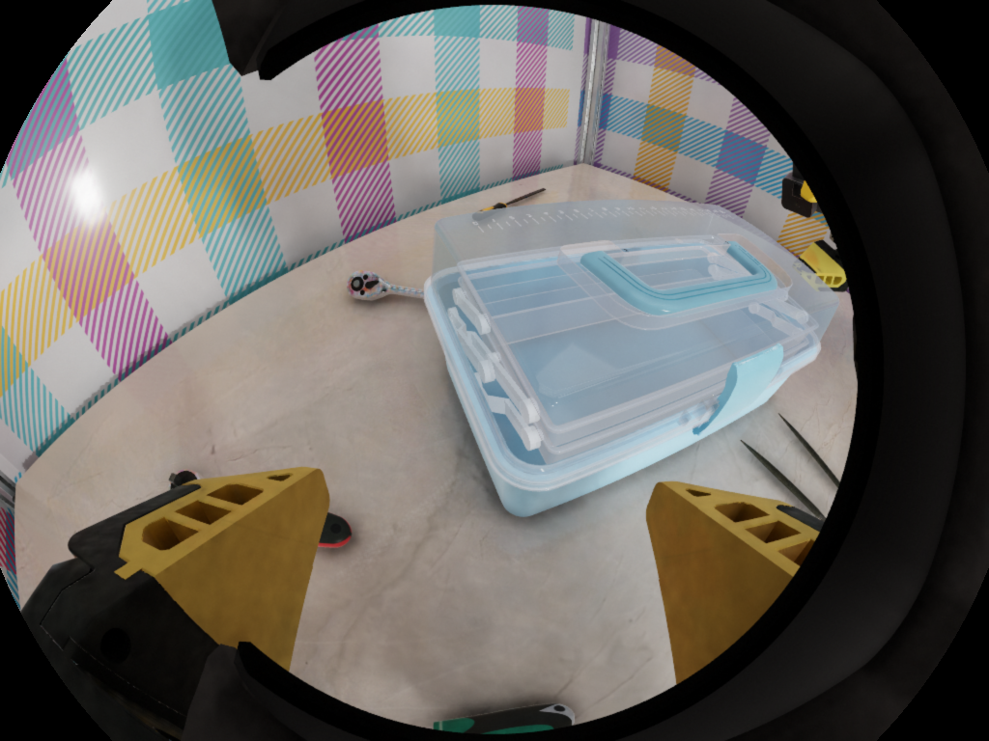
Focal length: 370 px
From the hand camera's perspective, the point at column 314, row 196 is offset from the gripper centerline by 10.5 centimetres up.
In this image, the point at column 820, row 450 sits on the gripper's right.
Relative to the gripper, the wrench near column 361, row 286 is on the left.
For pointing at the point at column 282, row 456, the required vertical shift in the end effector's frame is down.
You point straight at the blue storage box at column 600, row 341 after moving 3.9 centimetres to the right and 2.8 centimetres up.
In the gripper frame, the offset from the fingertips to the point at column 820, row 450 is 28.4 centimetres to the right, 8.6 centimetres down and 10.6 centimetres forward.
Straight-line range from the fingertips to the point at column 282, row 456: 18.9 centimetres.
